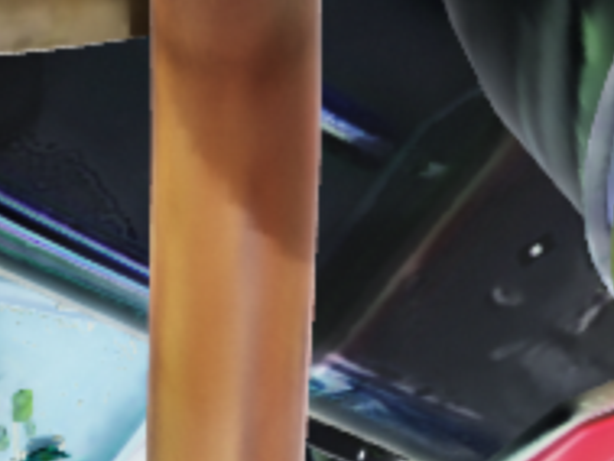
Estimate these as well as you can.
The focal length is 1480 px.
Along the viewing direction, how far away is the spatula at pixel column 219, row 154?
Somewhere near 5.5 in.
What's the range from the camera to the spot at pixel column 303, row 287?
I'd say 6.1 in.
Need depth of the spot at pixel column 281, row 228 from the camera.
5.8 in, roughly.
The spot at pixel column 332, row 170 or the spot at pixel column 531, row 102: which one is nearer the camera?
The nearer one is the spot at pixel column 531, row 102.
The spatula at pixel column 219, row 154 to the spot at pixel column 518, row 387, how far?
Around 12.2 in, point to point.
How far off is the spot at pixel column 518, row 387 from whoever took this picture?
It's about 17.2 in away.
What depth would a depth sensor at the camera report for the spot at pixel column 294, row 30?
Looks like 5.3 in.
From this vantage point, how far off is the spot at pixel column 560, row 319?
Approximately 16.6 in.
